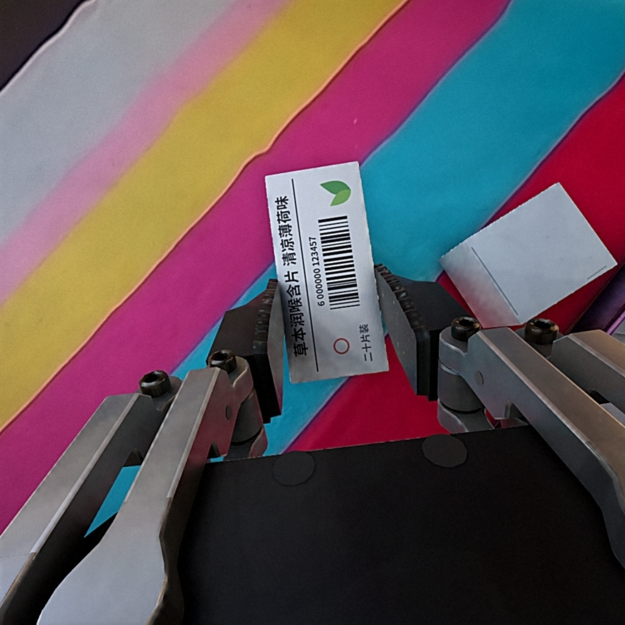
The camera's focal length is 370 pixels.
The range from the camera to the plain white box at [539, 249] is fourteen centimetres.
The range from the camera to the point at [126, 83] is nineteen centimetres.
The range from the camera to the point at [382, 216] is eighteen centimetres.
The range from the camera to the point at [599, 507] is four centimetres.
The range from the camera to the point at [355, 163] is thirteen centimetres.
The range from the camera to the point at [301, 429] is seventeen centimetres.
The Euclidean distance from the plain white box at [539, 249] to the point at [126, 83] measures twenty-one centimetres.
